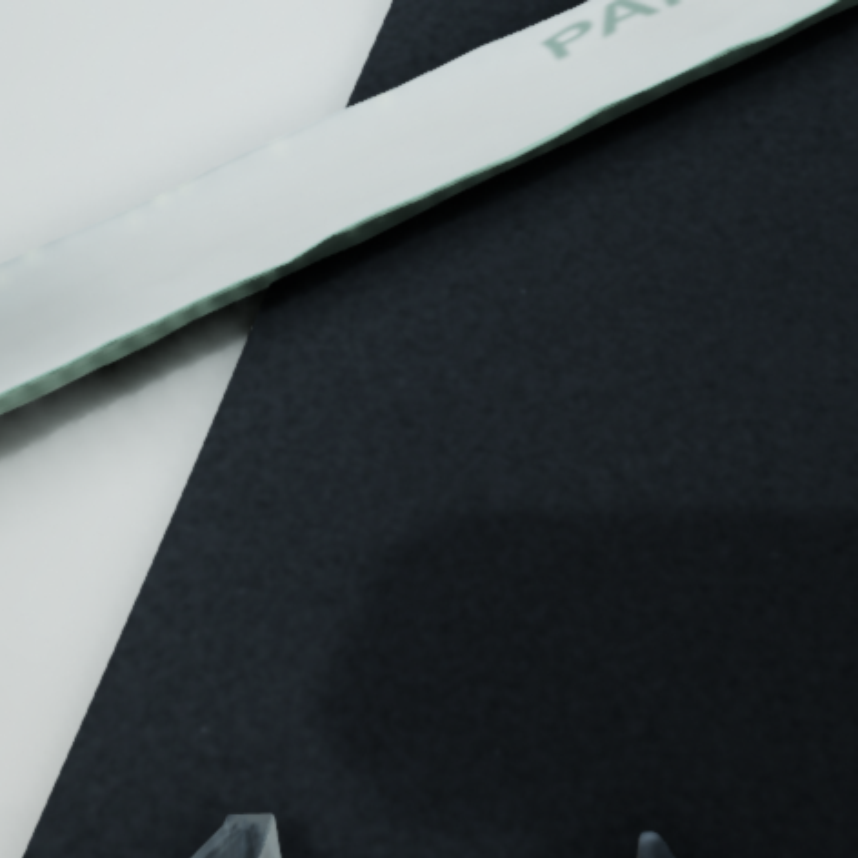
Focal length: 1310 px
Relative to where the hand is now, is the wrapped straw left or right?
left

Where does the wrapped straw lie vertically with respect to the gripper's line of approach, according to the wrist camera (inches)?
1.8 up

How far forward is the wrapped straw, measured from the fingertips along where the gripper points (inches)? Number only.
1.7

